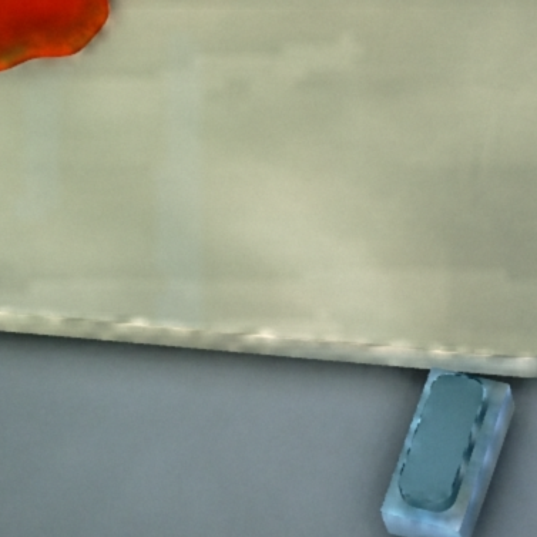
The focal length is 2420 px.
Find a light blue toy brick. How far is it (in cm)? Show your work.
Location: (433, 507)
Endpoints: (404, 443), (492, 473)
Size in the image = sqrt((492 - 404)^2 + (473 - 443)^2) = 93 px
Actual size: about 1.8 cm
Distance = focal length * actual size / size in the image = 2420 * 1.8 / 93 = 46.8 cm
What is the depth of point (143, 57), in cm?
51.7
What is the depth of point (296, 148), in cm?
49.9
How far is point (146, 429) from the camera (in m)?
0.484
